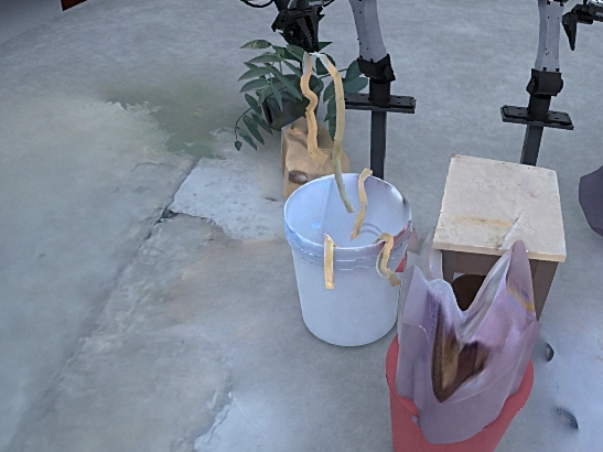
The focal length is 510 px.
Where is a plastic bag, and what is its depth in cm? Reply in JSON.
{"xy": [499, 331], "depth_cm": 82.7}
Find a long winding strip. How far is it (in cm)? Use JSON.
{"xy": [316, 157], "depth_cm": 119.3}
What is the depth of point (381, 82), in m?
1.362
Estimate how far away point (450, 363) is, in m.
0.859
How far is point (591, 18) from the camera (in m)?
0.975
